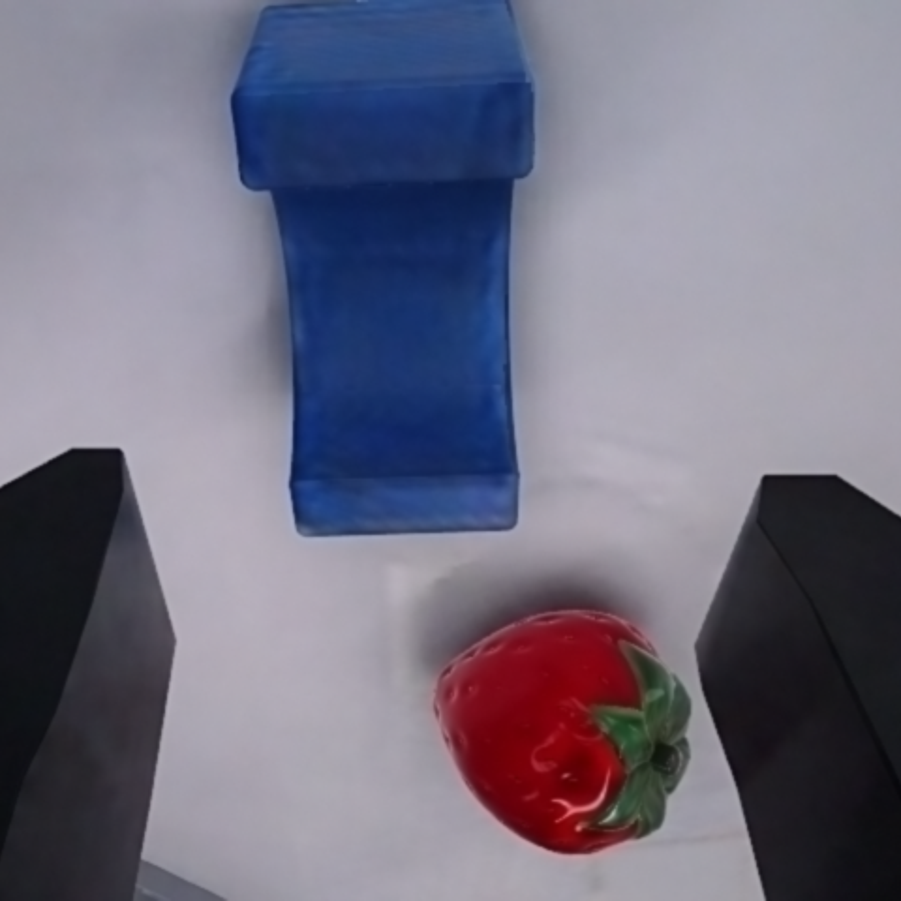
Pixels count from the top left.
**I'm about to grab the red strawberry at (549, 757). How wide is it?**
4.0 cm

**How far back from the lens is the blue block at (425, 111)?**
9.4 cm

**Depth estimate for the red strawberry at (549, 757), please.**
15.4 cm

